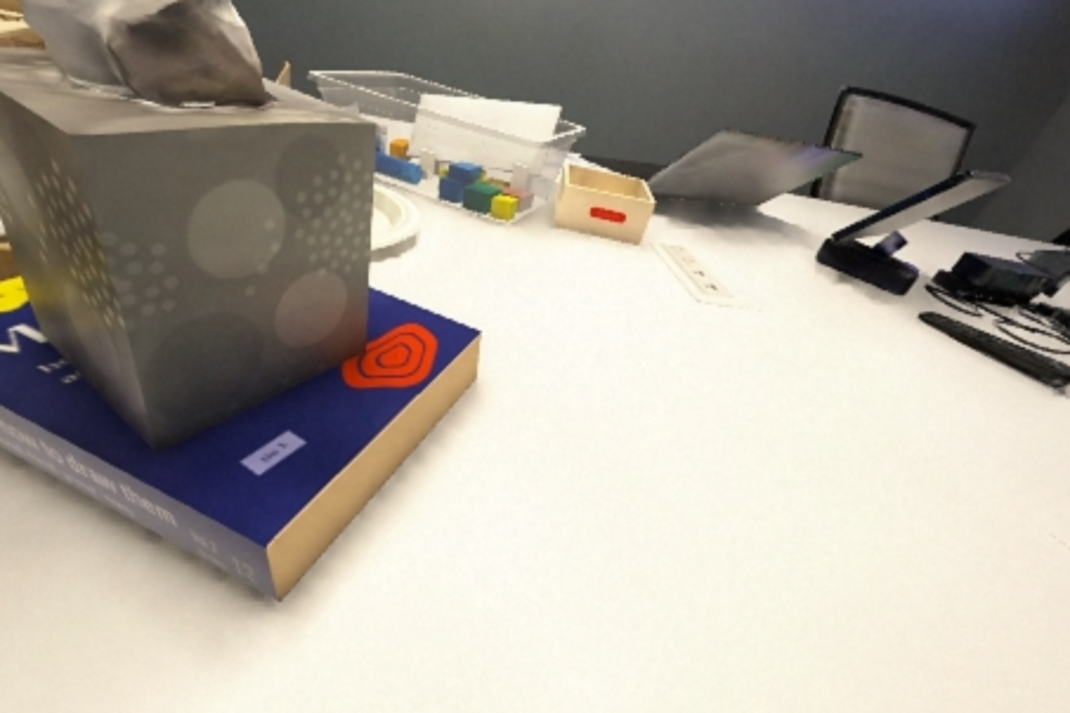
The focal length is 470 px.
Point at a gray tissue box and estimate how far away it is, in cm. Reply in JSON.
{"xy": [152, 305], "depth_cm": 17.2}
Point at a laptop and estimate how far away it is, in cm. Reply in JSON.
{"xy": [712, 175], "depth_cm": 83.9}
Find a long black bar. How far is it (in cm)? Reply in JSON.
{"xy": [1045, 371], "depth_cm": 56.9}
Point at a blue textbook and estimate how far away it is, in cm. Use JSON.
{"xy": [305, 494], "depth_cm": 20.0}
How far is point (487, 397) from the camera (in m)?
0.344
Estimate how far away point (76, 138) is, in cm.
13.4
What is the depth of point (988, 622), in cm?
27.7
